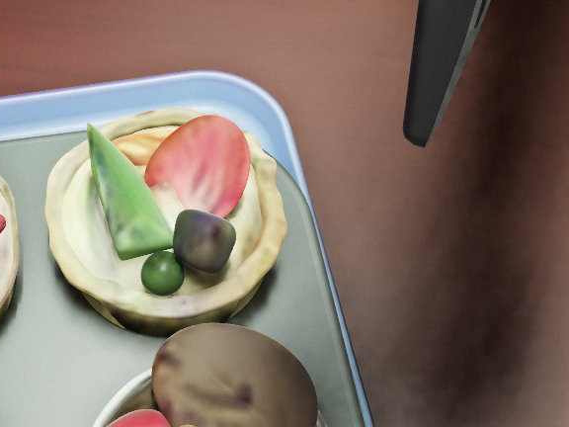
Operator: Between the fruit tart cupcake at pixel (125, 205) and the surface at (0, 115), which is further from where the shot was taken? Answer in a sentence.
Robot: The surface at (0, 115) is farther.
Operator: Estimate how far from the lens the surface at (344, 142) is. I need it in mm. Tell me briefly.
Robot: 396 mm or so.
Operator: Estimate how far from the lens the surface at (545, 43) is. I need it in mm. Tell me briefly.
Robot: 428 mm.
Operator: Which object lies further away from the lens, the surface at (404, 298) or the surface at (229, 349)? Tell me briefly.
Robot: Probably the surface at (404, 298).
Operator: Let me know the depth of the surface at (93, 347). I need it in mm. Tell me briefly.
Robot: Roughly 313 mm from the viewpoint.
Operator: From the camera, how far is the surface at (442, 229)? I need it in mm. Answer in a sentence.
Robot: It's about 379 mm away.
Operator: Estimate the true distance between the fruit tart cupcake at pixel (125, 205) and the surface at (229, 349). I need it in mm. Tell me briefly.
Robot: roughly 53 mm
